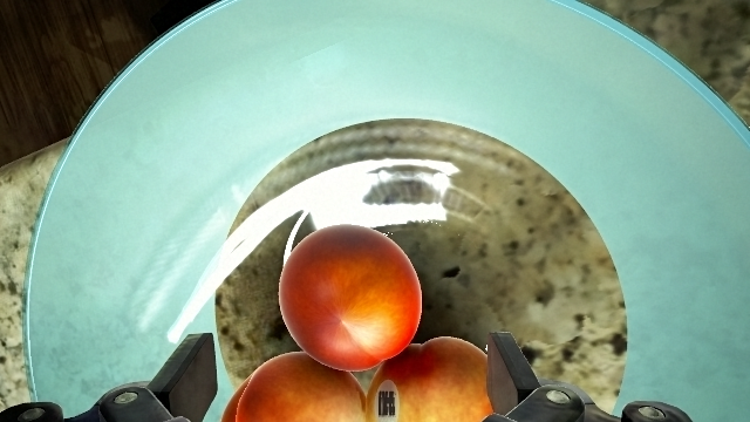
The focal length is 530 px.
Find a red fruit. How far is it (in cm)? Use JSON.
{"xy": [334, 278], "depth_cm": 22.1}
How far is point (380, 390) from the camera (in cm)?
23.4
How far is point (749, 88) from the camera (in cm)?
23.1
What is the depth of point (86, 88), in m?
1.386
